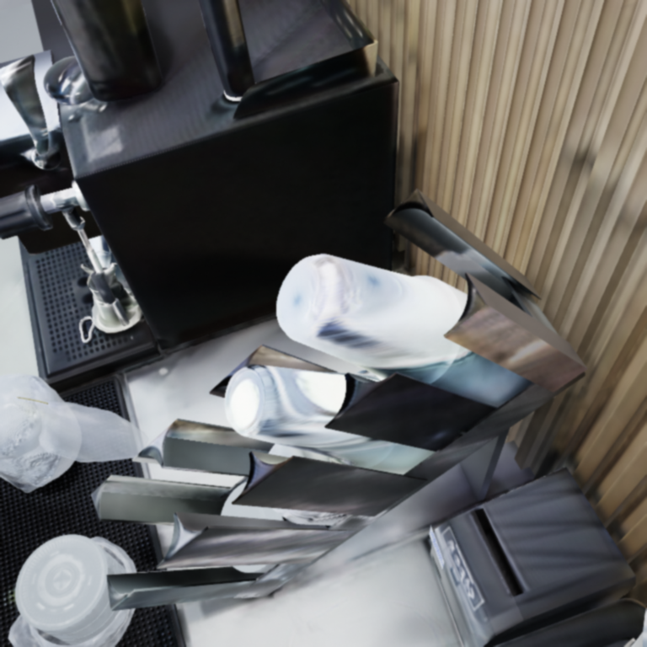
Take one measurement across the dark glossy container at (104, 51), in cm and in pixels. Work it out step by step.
Physical size ≈ 8.2 cm
Edge pixels: (74, 53), (149, 32)
Size in the image = √((149 - 74)² + (53 - 32)²) = 78 px
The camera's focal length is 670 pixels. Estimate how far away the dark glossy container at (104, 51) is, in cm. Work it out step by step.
Depth = focal length × physical size / size in the image = 670 × 8.2 / 78 = 70.4 cm
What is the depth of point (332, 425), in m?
0.499
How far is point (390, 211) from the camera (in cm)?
90.5
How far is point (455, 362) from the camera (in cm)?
51.6
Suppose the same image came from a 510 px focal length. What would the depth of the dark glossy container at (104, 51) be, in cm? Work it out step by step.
Depth = focal length × physical size / size in the image = 510 × 8.2 / 78 = 53.6 cm
